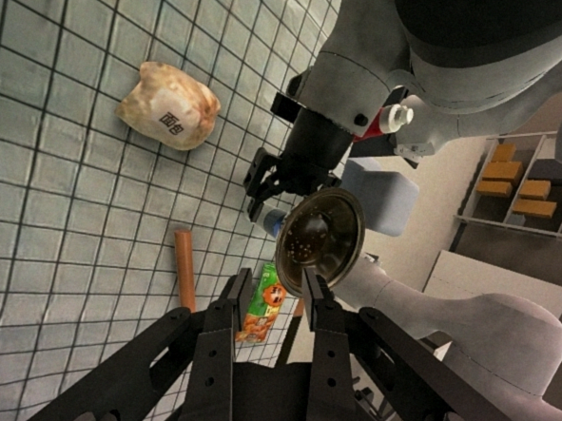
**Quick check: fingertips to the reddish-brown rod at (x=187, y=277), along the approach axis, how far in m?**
0.173 m

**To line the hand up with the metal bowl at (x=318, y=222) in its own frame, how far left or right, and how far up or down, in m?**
Right: 0.051 m, up: 0.013 m

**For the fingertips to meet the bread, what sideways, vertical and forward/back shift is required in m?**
Left: 0.149 m, up: 0.158 m, forward: 0.158 m

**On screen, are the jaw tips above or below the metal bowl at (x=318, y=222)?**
Below

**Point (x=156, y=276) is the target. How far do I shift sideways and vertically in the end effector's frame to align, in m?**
Left: 0.216 m, down: 0.098 m

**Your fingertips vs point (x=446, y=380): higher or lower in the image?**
Higher

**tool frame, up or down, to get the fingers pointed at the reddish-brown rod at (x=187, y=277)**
Down

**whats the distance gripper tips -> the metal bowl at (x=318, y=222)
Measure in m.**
0.131 m

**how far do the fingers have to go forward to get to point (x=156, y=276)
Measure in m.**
0.173 m

